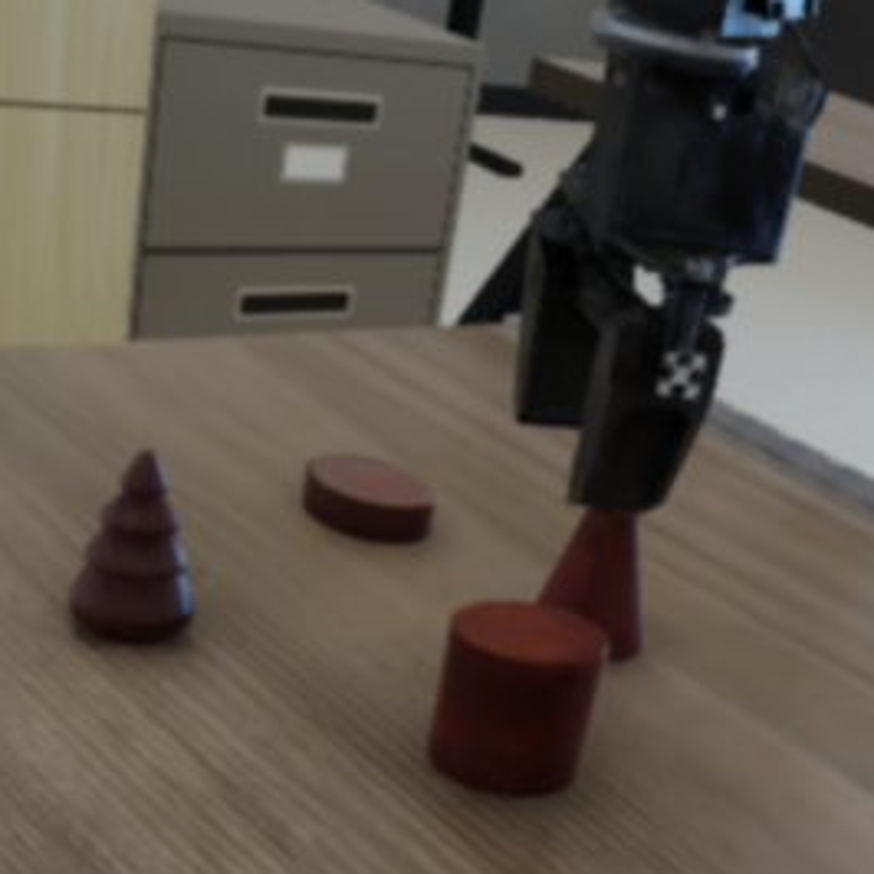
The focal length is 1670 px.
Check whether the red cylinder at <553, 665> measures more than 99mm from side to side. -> Nope
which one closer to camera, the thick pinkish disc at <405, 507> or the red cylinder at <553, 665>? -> The red cylinder
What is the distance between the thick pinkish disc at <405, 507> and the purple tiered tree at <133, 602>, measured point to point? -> 121mm
